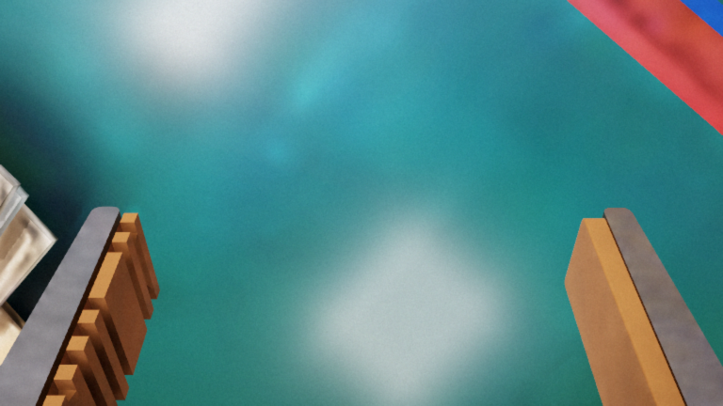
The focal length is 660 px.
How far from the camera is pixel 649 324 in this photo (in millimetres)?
79

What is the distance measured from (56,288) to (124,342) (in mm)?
12

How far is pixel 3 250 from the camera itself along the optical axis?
0.663ft

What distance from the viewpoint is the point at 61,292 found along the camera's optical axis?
8.3cm

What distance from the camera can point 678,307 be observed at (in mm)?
81

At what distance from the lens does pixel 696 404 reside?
0.231 feet

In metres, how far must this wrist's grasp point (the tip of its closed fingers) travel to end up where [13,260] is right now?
0.148

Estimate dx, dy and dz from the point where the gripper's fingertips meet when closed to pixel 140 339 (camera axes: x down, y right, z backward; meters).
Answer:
(0.013, -0.032, 0.005)

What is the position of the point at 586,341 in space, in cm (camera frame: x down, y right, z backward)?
(2.0, 3.2, -9.3)

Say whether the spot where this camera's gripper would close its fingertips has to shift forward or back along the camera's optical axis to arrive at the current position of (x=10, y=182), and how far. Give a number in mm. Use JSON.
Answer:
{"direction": "forward", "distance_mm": 84}

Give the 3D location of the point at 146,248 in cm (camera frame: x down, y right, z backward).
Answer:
(0.7, -3.2, -9.8)

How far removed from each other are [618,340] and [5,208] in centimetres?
17.3

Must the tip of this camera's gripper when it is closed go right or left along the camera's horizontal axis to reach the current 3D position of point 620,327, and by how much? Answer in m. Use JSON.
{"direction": "right", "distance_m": 0.032}

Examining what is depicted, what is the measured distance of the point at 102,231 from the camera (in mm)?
91

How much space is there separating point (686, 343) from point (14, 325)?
0.213 meters

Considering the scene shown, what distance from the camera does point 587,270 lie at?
93mm

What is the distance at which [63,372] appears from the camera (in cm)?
7.3

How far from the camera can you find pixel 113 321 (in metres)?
0.085

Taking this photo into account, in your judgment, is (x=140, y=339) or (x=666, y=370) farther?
(x=140, y=339)

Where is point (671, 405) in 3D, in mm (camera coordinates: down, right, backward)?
(22, 33, -71)

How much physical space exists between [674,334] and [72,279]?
2.92 inches

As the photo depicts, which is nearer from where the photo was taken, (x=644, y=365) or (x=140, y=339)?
(x=644, y=365)

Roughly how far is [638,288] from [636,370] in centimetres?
1.2
